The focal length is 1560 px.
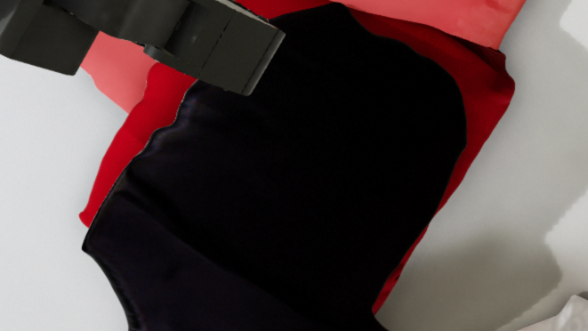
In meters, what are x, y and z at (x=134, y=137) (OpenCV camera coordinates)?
(-0.072, -0.013, 0.703)

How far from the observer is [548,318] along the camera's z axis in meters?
0.75

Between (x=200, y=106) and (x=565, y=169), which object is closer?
(x=200, y=106)

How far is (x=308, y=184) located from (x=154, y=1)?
0.20m

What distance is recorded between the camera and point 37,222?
74.0cm

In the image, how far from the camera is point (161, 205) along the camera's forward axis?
2.249 ft

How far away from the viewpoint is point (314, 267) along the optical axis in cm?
67.7

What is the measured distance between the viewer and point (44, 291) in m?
0.74

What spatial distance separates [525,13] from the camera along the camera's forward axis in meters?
0.75

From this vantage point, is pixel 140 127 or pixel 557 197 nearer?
pixel 140 127

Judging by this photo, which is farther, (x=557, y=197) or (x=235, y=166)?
(x=557, y=197)

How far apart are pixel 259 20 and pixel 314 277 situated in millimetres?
174

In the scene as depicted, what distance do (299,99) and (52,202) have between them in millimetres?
139

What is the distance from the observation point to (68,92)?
738 mm

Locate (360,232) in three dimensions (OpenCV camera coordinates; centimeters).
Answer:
(2.9, 2.9, 67.6)

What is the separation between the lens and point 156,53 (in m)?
0.51

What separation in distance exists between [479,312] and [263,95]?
0.526 ft
